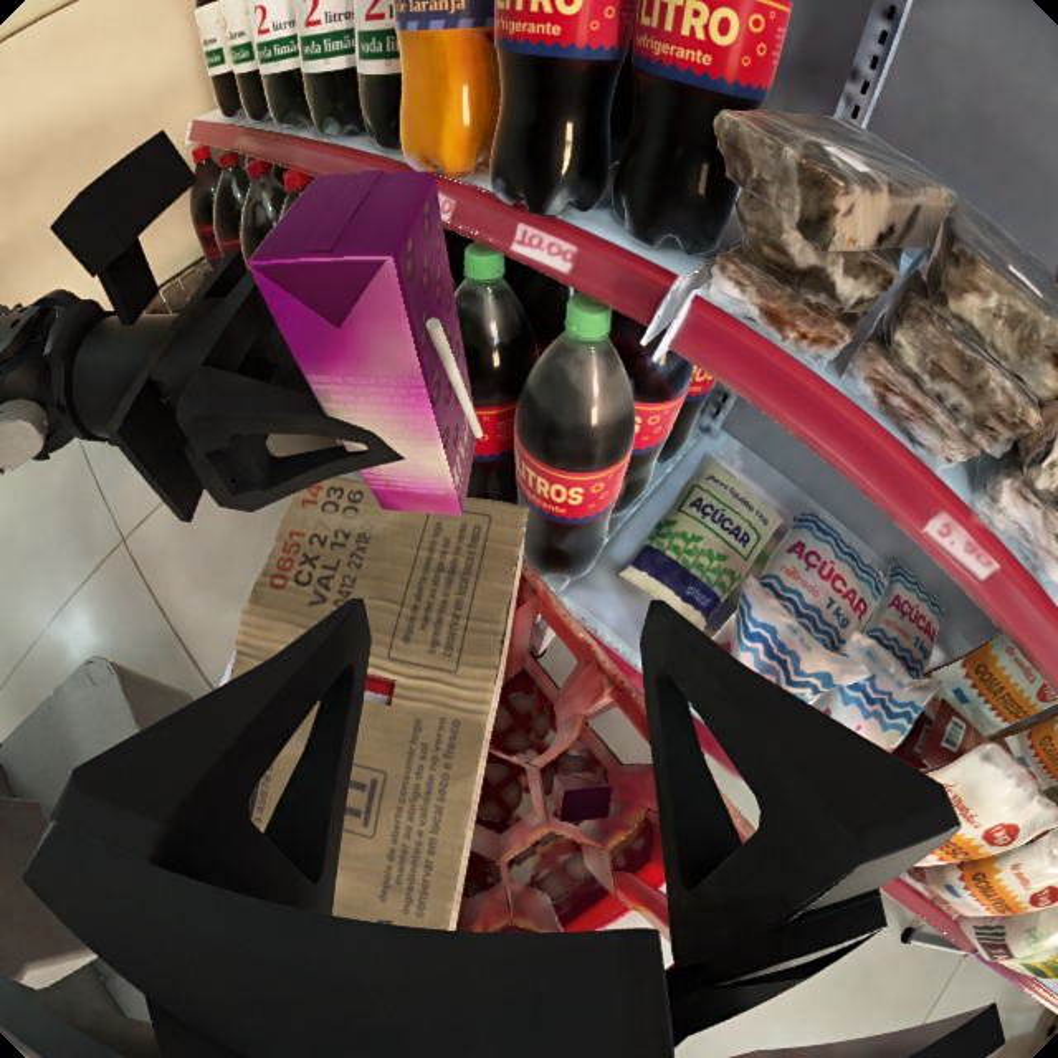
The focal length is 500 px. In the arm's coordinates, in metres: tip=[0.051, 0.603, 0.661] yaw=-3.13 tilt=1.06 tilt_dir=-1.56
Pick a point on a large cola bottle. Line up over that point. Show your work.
Large cola bottle: pixel (552, 63)
Going straight down, the gripper lands at: (503, 744)
Offset right in the image: about 0.012 m
Offset up in the image: about 0.281 m
Image right, in the arm's axes = (cos(yaw), sin(yaw)) = (cos(-3.13), sin(-3.13)) = (-1.000, -0.012)
Image up, in the arm's axes = (-sin(yaw), cos(yaw)) = (0.012, -1.000)
Move = offset right * image right + offset up * image up = 0.012 * (-1.000, -0.012) + 0.281 * (0.012, -1.000) = (-0.009, -0.281) m
Goal = tip + move = (0.051, 0.603) + (-0.009, -0.281) = (0.042, 0.322) m
Length of the move = sqrt((-0.009)^2 + (-0.281)^2) = 0.281 m
Lined up before moving (within 0.02 m)? 0.281 >= 0.02, so no
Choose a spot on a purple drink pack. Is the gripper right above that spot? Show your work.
Purple drink pack: pixel (354, 283)
Going straight down, the gripper lands at: (503, 744)
Offset right in the image: about -0.037 m
Offset up in the image: about 0.062 m
Image right, in the arm's axes = (cos(yaw), sin(yaw)) = (cos(-3.13), sin(-3.13)) = (-1.000, -0.012)
Image up, in the arm's axes = (-sin(yaw), cos(yaw)) = (0.012, -1.000)
Move = offset right * image right + offset up * image up = -0.037 * (-1.000, -0.012) + 0.062 * (0.012, -1.000) = (0.038, -0.062) m
Goal = tip + move = (0.051, 0.603) + (0.038, -0.062) = (0.089, 0.541) m
Length of the move = sqrt(0.038^2 + (-0.062)^2) = 0.073 m
Lined up (within 0.02 m)? 0.073 >= 0.02, so no
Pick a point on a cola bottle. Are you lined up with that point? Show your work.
Cola bottle: pixel (564, 433)
Going straight down, the gripper lands at: (503, 744)
Offset right in the image: about 0.037 m
Offset up in the image: about 0.189 m
Image right, in the arm's axes = (cos(yaw), sin(yaw)) = (cos(-3.13), sin(-3.13)) = (-1.000, -0.012)
Image up, in the arm's axes = (-sin(yaw), cos(yaw)) = (0.012, -1.000)
Move = offset right * image right + offset up * image up = 0.037 * (-1.000, -0.012) + 0.189 * (0.012, -1.000) = (-0.035, -0.189) m
Goal = tip + move = (0.051, 0.603) + (-0.035, -0.189) = (0.016, 0.414) m
Length of the move = sqrt((-0.035)^2 + (-0.189)^2) = 0.192 m
Lined up (within 0.02 m)? 0.192 >= 0.02, so no
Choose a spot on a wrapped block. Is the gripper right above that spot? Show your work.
Wrapped block: pixel (759, 151)
Going straight down, the gripper lands at: (503, 744)
Offset right in the image: about 0.096 m
Offset up in the image: about 0.176 m
Image right, in the arm's axes = (cos(yaw), sin(yaw)) = (cos(-3.13), sin(-3.13)) = (-1.000, -0.012)
Image up, in the arm's axes = (-sin(yaw), cos(yaw)) = (0.012, -1.000)
Move = offset right * image right + offset up * image up = 0.096 * (-1.000, -0.012) + 0.176 * (0.012, -1.000) = (-0.094, -0.177) m
Goal = tip + move = (0.051, 0.603) + (-0.094, -0.177) = (-0.043, 0.426) m
Length of the move = sqrt((-0.094)^2 + (-0.177)^2) = 0.200 m
Lined up (within 0.02 m)? 0.200 >= 0.02, so no
